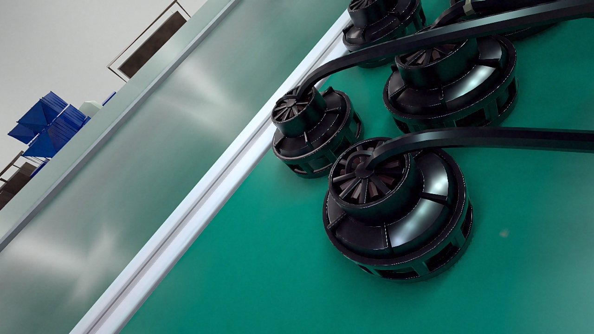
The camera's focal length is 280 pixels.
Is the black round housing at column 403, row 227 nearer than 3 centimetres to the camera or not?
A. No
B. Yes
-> A.
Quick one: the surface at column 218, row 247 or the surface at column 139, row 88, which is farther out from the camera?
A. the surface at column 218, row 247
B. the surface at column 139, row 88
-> B.
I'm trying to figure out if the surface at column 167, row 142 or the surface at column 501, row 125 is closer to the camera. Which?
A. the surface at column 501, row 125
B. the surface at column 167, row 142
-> A.
